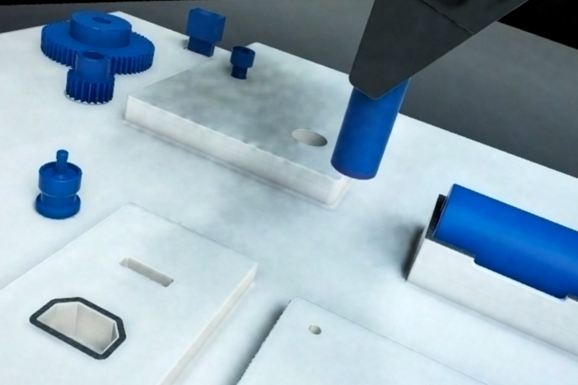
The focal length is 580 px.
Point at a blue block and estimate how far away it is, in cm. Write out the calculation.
Location: (205, 40)
Edges: (196, 52), (209, 11)
Apparent span = sqrt((209 - 196)^2 + (52 - 11)^2) = 43 px
Actual span ≈ 2.8 cm
Distance from the camera = focal length * actual span / apparent span = 580 * 2.8 / 43 = 37.8 cm
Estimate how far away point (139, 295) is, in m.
0.16
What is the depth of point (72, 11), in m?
0.42
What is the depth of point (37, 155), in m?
0.23
